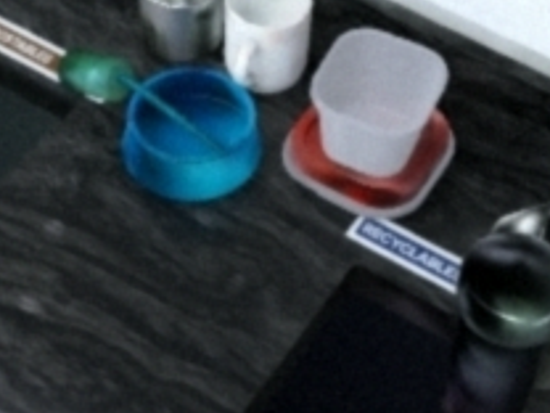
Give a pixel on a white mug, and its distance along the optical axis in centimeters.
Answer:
(265, 33), 125.3 centimeters

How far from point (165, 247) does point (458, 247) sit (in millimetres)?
255

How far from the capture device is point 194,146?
4.194ft

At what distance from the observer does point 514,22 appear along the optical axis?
0.731 m

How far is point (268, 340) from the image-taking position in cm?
116.1

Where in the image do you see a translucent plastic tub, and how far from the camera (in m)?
[400, 83], 1.225 m

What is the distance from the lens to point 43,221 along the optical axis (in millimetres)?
1226

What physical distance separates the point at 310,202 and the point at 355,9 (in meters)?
0.184

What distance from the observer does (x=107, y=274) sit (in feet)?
3.920

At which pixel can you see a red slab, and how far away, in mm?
(392, 194), 1184 mm

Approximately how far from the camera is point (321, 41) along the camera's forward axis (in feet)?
4.378

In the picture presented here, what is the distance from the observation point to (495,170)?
1.280 meters

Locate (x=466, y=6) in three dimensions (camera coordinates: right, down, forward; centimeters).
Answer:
(10.3, -10.8, 74.3)

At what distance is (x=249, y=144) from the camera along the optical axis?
124.6 cm

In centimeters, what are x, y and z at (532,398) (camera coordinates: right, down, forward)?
(21.0, 15.6, 113.5)

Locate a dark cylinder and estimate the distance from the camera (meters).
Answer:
[490,353], 1.010 meters
